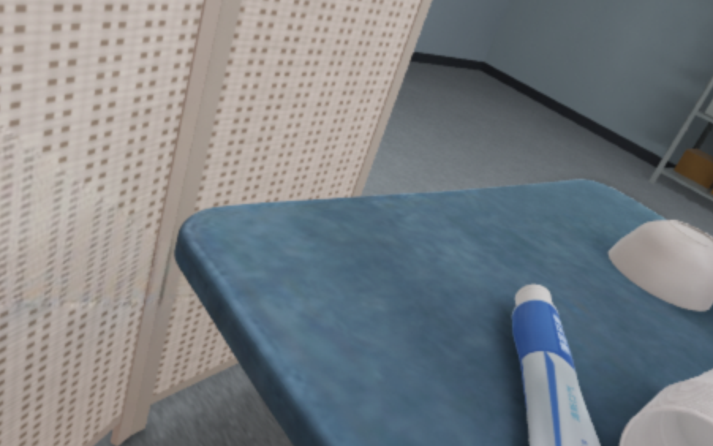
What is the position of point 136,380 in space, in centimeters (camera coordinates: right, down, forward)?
(-38.9, 27.7, 108.2)

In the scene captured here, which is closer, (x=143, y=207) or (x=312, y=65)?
(x=143, y=207)

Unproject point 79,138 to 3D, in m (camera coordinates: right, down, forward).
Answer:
(-0.312, -0.096, 0.685)

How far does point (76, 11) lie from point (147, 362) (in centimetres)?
67.4

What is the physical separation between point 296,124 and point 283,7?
222 millimetres

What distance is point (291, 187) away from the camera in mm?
1137

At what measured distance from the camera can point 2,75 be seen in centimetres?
56.0

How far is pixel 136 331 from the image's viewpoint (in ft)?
3.304

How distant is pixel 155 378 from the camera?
113.0 cm

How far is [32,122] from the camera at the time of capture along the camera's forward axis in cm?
61.6

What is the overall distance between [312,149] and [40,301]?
53.1 cm

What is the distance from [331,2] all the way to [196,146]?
1.019 feet

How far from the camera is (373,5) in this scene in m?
1.030

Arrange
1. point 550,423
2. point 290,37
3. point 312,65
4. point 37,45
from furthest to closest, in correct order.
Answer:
point 312,65 > point 290,37 > point 37,45 > point 550,423

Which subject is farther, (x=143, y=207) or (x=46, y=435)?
(x=46, y=435)

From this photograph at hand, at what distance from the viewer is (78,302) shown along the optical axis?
829 mm

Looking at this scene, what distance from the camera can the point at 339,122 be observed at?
1.140 meters

